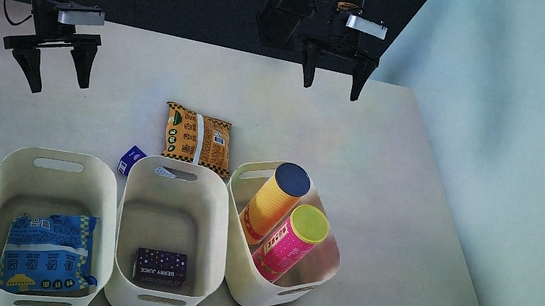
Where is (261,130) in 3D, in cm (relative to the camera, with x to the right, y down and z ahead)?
(-2.5, -5.0, 136.2)

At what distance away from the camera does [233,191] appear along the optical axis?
3.855 feet

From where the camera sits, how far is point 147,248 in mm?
1086

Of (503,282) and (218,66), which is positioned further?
(218,66)

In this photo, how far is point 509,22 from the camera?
1382mm

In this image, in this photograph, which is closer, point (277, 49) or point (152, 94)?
point (152, 94)

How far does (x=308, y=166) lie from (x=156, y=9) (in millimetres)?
1420

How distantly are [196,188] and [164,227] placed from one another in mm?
100

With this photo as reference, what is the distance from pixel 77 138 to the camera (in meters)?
1.152

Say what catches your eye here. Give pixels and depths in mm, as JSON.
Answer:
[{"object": "purple juice box", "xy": [166, 270], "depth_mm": 1045}, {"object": "blue snack bag", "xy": [38, 254], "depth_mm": 932}, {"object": "orange chips can", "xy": [261, 219], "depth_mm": 1101}, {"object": "pink chips can", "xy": [287, 243], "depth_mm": 1017}]

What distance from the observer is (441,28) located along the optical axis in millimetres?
1606

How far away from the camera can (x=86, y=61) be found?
1.026 metres

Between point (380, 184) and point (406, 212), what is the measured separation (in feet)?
0.286

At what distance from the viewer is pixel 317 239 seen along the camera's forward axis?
997 mm

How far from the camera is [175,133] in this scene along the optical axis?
121.1 cm

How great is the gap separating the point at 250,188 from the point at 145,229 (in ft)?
0.723

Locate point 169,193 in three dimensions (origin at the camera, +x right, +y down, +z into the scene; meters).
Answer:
(-0.191, 0.075, 1.118)

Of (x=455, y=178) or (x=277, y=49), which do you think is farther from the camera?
(x=277, y=49)
